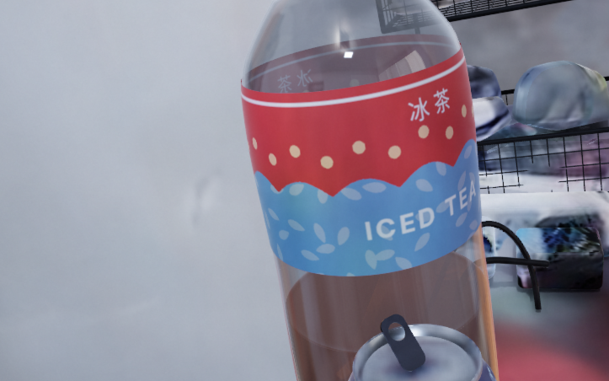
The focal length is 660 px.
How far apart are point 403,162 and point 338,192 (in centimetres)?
3.1

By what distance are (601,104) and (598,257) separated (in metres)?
0.142

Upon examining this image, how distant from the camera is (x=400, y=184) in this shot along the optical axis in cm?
28.2

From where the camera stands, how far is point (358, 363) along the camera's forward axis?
0.927 ft

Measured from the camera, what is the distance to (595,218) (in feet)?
1.659

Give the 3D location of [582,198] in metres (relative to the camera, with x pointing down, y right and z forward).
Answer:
(0.006, 0.218, 0.516)

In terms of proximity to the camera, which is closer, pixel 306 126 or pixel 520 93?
pixel 306 126

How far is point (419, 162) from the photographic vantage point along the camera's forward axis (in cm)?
28.1

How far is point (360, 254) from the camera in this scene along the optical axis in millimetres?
294

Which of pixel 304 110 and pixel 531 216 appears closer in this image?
pixel 304 110

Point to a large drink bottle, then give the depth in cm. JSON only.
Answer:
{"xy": [365, 66], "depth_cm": 26.8}

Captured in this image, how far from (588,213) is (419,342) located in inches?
10.89

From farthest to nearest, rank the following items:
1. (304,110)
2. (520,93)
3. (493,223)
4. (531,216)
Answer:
(520,93), (531,216), (493,223), (304,110)

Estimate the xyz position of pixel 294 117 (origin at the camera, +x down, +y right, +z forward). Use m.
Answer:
(-0.031, -0.004, 0.279)

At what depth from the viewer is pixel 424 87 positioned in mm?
274

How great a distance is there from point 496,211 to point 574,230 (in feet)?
0.194

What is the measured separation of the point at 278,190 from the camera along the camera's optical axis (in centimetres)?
30.1

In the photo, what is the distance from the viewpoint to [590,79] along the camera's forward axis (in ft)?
1.767
